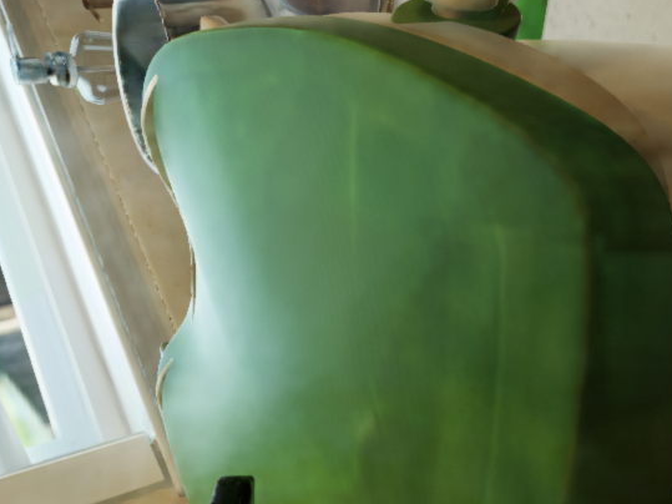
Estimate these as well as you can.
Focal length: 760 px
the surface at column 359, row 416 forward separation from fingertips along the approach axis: 1.0 inches
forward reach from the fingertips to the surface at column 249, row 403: 3.4 inches
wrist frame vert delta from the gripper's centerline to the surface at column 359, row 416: up by 0.3 inches
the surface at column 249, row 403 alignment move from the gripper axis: left by 2.1 inches, down by 0.4 inches
